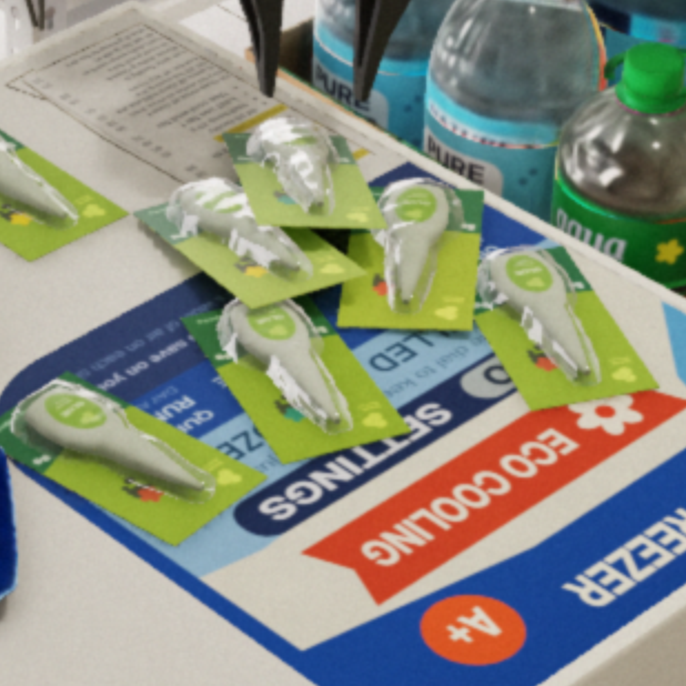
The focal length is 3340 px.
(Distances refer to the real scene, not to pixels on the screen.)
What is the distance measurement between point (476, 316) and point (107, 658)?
28.0cm

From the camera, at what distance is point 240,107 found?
5.390 feet

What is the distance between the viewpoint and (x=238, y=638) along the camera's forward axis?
52.10 inches

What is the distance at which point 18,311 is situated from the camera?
58.97 inches

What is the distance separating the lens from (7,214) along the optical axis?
1557 mm

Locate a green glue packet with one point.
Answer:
(5,194)

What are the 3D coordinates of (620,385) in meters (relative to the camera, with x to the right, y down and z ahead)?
(0.121, 0.018, 1.464)

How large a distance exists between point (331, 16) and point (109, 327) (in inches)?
57.20

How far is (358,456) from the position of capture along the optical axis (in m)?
1.42

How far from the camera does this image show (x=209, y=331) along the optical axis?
4.877 feet

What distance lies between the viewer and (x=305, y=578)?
135.4cm

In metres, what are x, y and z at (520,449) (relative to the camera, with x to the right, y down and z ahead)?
(0.076, 0.046, 1.428)

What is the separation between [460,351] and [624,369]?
0.07 metres

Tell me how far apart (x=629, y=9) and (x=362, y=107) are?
252mm

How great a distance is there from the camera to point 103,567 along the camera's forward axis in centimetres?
135.6
